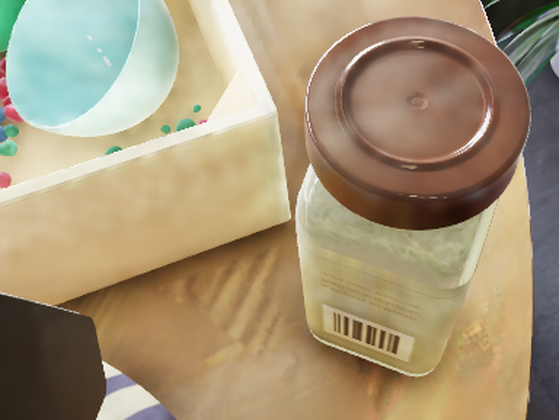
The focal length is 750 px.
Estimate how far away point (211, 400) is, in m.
0.225
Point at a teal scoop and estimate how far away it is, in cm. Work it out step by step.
Location: (92, 85)
Endpoints: (6, 68), (177, 68)
Apparent span = 177 - 6 = 171 px
True span ≈ 5.9 cm
Distance = focal length × true span / apparent span = 750 × 5.9 / 171 = 25.9 cm
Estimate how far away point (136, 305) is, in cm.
23.9
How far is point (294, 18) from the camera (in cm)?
29.6
